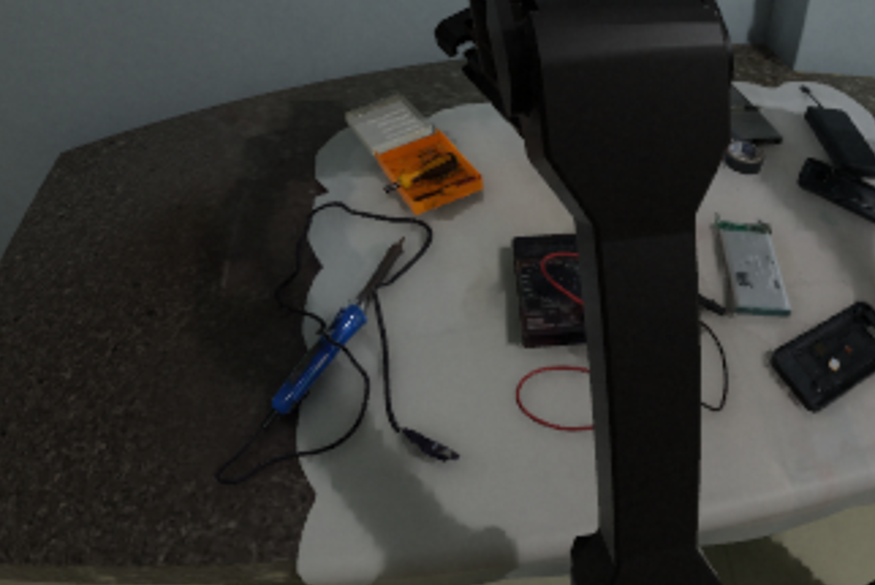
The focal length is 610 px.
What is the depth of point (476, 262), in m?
0.61
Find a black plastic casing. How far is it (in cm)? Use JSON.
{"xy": [813, 385], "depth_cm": 48.7}
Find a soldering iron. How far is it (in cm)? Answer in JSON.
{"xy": [313, 363], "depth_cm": 52.7}
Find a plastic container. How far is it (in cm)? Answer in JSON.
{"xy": [381, 140], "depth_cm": 75.5}
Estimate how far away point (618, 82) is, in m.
0.18
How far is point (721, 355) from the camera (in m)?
0.52
